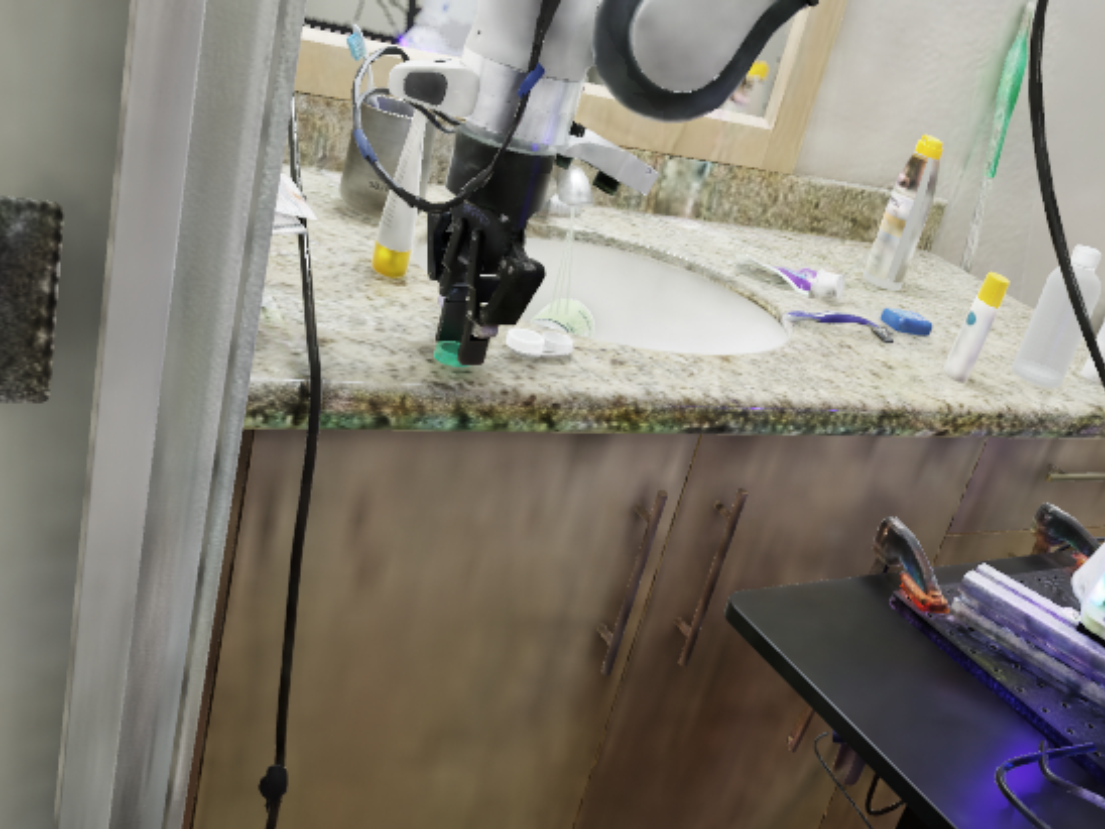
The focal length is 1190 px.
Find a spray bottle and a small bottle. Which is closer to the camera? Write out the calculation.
Spray bottle: pixel (894, 243), depth: about 152.0 cm
Small bottle: pixel (974, 321), depth: about 123.8 cm
Compare the depths: 123.8 < 152.0
Answer: small bottle
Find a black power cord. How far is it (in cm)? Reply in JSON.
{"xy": [315, 404], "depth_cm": 82.0}
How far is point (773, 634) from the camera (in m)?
0.928
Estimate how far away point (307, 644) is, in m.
0.977
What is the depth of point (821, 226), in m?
1.723
